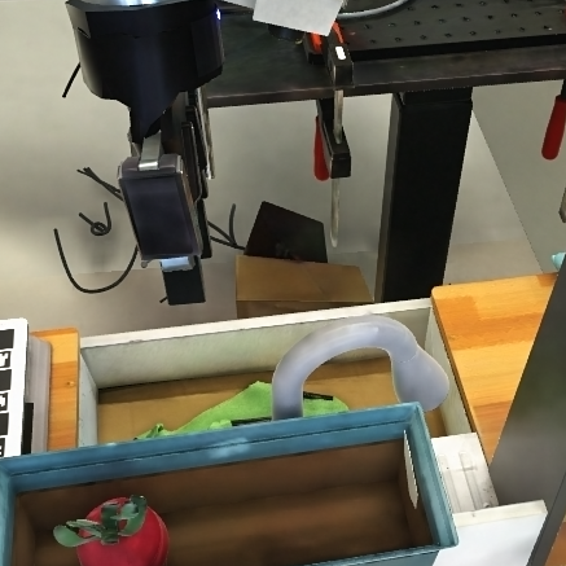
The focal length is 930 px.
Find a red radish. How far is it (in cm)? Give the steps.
Pixel: (118, 557)
Opposite edges: (81, 565), (164, 524)
Size in the image = √((164 - 81)² + (565 - 524)²) = 93 px
Actual size ≈ 5.1 cm
Depth = focal length · actual size / size in the image = 930 · 5.1 / 93 = 51.0 cm
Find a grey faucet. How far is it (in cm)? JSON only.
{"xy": [337, 337], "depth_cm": 55.9}
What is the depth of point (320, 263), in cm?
148.2
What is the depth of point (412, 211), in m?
1.122
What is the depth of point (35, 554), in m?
0.571
